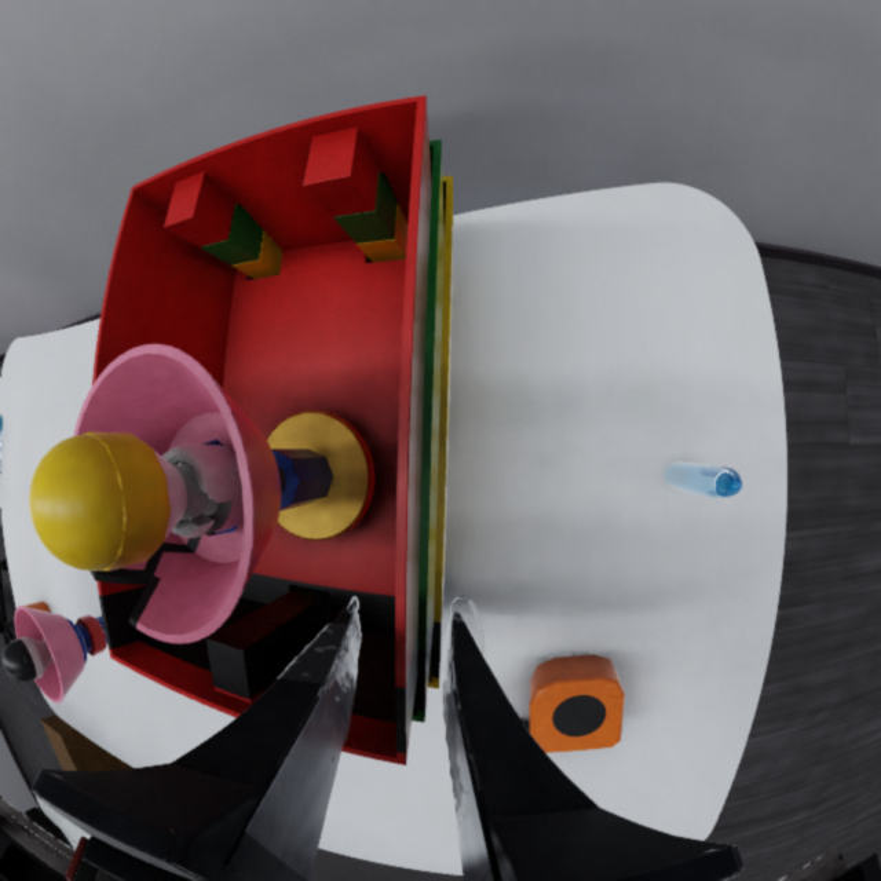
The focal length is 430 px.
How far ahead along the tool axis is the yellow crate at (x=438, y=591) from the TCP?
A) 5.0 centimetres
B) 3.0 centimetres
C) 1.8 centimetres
B)
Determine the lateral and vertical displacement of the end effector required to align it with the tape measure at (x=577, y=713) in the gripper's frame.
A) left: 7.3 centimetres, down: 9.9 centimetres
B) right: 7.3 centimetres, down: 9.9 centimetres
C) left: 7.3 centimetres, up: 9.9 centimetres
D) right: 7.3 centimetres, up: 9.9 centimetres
B)
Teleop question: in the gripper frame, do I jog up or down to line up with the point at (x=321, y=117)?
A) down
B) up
B)
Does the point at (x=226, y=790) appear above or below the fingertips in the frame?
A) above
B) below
B)
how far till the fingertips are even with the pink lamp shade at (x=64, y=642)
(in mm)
29 millimetres
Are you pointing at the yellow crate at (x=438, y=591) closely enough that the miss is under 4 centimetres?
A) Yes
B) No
A)
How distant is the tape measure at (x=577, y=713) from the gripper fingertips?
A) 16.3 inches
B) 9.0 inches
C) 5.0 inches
C)
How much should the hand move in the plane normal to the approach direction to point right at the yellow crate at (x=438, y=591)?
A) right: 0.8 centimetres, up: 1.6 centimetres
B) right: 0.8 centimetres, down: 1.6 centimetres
B)
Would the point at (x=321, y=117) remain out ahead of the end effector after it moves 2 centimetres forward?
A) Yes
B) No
A)
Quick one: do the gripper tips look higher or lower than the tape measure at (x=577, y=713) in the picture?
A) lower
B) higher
B)
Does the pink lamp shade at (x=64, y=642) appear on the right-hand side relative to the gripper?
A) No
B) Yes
A)
